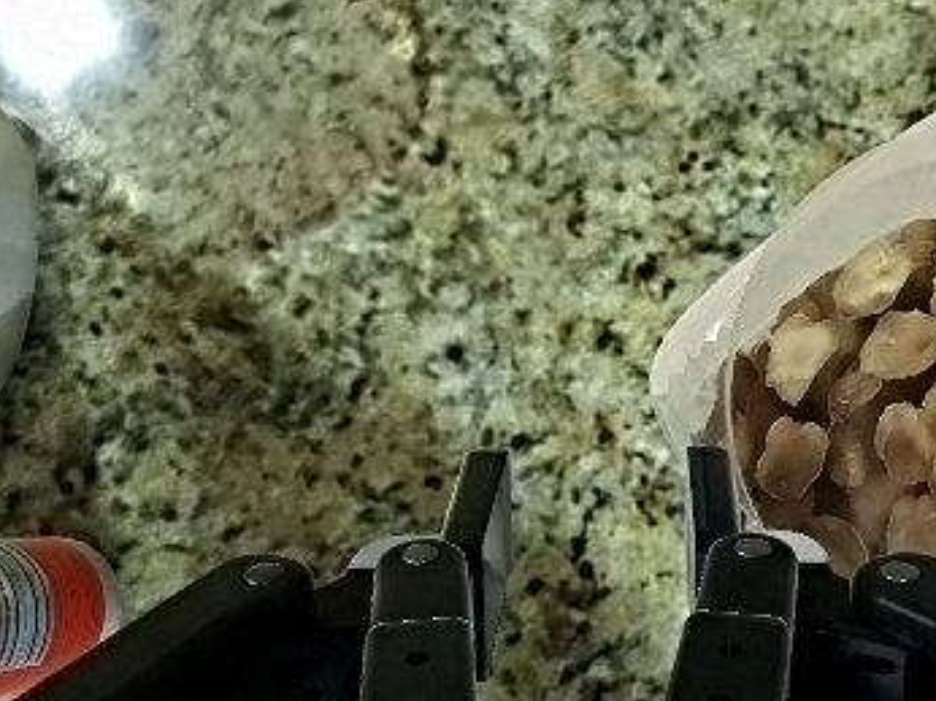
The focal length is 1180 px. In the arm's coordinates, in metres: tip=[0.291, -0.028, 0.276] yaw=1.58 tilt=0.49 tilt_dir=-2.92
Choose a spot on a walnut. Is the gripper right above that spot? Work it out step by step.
Walnut: at (915, 345)
Where the gripper would land: (681, 506)
Offset right in the image ≈ 0.071 m
Offset up in the image ≈ 0.044 m
Image right, in the arm's axes = (cos(yaw), sin(yaw)) = (cos(1.58), sin(1.58)) = (-0.009, 1.000)
Image up, in the arm's axes = (-sin(yaw), cos(yaw)) = (-1.000, -0.009)
Move = offset right * image right + offset up * image up = 0.071 * (-0.009, 1.000) + 0.044 * (-1.000, -0.009) = (-0.045, 0.071) m
New position = tip + move = (0.291, -0.028) + (-0.045, 0.071) = (0.246, 0.043) m
Distance to move = sqrt((-0.045)^2 + 0.071^2) = 0.084 m
Lined up (within 0.02 m)? 0.084 >= 0.02, so no
